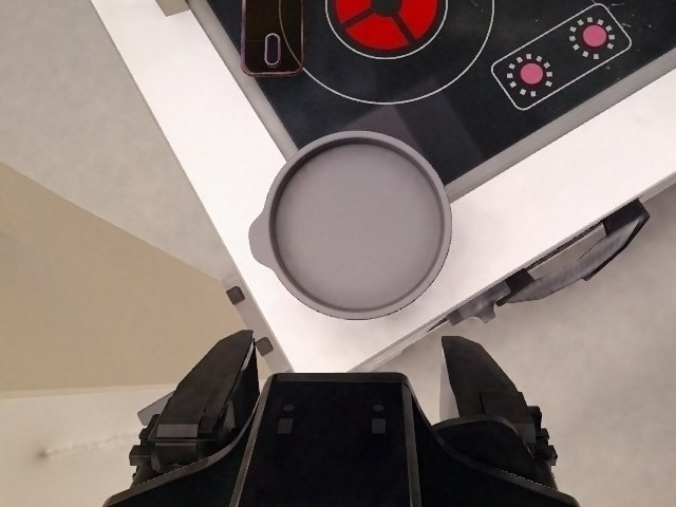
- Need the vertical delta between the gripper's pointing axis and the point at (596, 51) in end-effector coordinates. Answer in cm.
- Up by 8.0 cm.
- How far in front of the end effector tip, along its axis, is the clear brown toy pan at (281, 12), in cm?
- 14.9 cm.
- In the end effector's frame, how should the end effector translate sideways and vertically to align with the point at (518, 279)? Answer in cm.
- Right by 10.9 cm and down by 8.0 cm.
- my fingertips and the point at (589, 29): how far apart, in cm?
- 21.7 cm.
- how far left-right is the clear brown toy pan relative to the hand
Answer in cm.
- Left by 3.6 cm.
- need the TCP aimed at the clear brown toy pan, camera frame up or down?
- Up.
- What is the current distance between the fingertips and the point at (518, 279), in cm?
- 28.0 cm.
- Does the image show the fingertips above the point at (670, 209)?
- No.
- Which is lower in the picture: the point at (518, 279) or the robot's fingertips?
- The robot's fingertips.
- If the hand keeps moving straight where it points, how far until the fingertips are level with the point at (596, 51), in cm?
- 15.9 cm.
